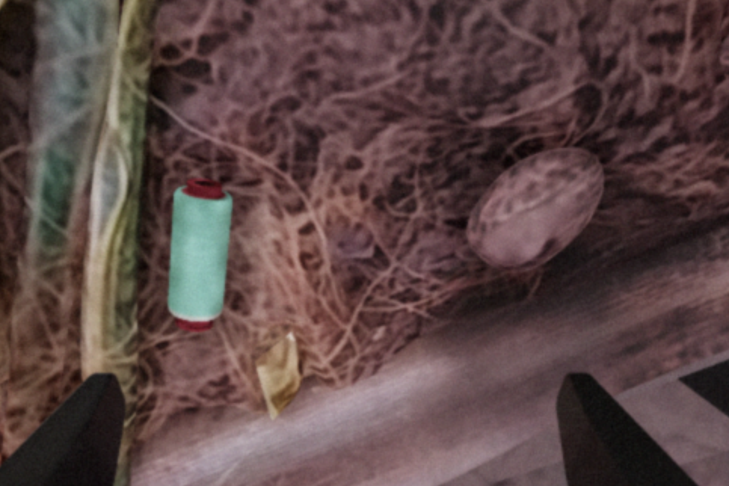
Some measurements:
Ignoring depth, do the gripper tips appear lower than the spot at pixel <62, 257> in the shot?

yes

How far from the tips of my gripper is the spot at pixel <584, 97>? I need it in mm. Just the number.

117

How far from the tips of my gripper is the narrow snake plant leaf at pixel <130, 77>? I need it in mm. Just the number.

141

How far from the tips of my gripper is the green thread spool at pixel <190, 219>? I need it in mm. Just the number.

116

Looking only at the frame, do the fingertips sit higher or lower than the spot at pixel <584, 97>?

lower

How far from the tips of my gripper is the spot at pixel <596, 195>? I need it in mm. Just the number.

129

